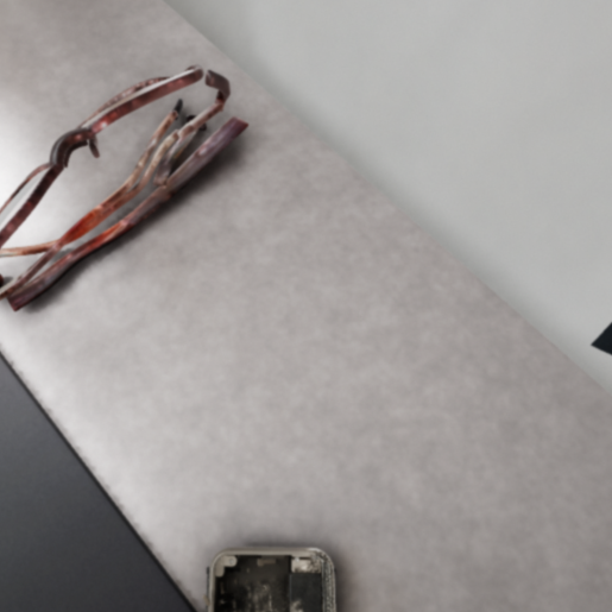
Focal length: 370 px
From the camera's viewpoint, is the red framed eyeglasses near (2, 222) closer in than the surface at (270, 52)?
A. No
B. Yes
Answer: B
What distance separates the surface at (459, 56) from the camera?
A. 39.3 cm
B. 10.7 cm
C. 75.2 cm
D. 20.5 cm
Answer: D
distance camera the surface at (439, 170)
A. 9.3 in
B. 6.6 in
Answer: A
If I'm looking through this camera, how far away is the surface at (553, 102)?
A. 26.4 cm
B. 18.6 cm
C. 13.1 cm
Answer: B
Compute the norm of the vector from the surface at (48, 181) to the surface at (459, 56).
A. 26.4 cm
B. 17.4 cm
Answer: B
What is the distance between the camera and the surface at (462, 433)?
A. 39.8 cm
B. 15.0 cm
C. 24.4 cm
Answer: B
